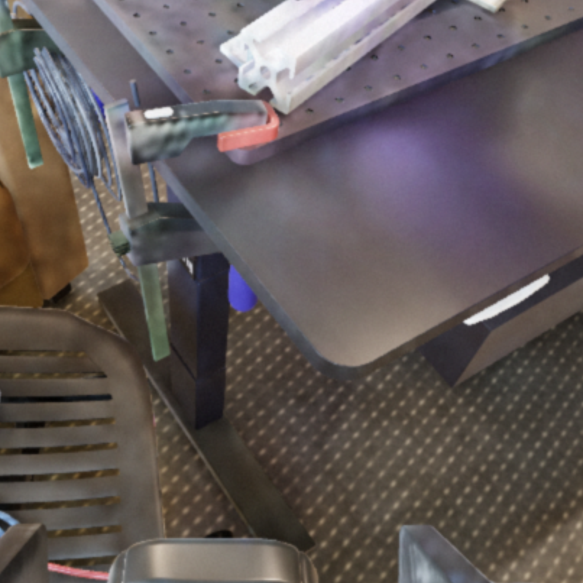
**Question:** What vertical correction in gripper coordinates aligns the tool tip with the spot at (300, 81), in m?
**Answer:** up 0.21

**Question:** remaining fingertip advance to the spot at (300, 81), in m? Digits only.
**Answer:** 0.31

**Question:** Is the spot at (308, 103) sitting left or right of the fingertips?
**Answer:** right

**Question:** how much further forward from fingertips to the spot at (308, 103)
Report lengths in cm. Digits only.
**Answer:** 32

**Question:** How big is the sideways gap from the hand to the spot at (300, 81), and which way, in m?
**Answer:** right 0.05

